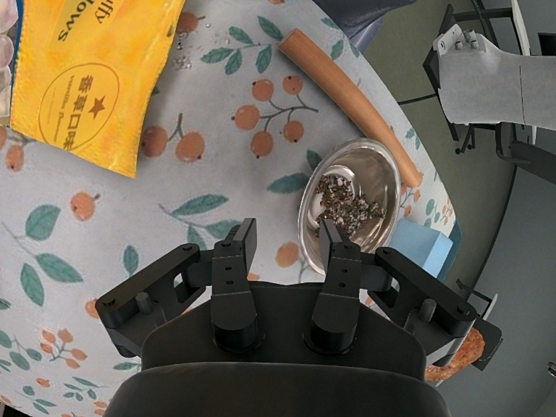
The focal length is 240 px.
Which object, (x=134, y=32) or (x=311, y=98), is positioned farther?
(x=311, y=98)

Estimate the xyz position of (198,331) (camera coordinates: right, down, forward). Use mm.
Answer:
(-23, 35, 60)

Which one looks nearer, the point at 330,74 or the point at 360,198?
the point at 330,74

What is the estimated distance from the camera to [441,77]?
0.275 metres

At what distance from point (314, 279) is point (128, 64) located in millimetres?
272

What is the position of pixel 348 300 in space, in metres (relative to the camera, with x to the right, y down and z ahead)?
(0.020, 0.026, 0.062)

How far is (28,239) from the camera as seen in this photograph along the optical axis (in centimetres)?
12.2

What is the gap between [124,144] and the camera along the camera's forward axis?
0.129 m

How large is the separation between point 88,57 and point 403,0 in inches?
15.08

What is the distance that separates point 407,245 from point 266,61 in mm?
287

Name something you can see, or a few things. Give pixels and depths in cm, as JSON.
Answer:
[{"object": "thick wooden stick", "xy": [300, 42], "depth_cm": 16.1}, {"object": "metal bowl", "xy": [373, 163], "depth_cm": 22.5}]

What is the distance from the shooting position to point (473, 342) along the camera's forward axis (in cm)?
19.6

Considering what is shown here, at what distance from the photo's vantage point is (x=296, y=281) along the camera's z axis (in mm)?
262

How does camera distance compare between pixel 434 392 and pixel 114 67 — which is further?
pixel 114 67

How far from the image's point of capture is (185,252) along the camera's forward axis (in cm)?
10.4

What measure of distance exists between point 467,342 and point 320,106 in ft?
1.077

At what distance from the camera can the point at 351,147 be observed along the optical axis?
0.188m

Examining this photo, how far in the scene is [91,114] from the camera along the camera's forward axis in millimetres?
106
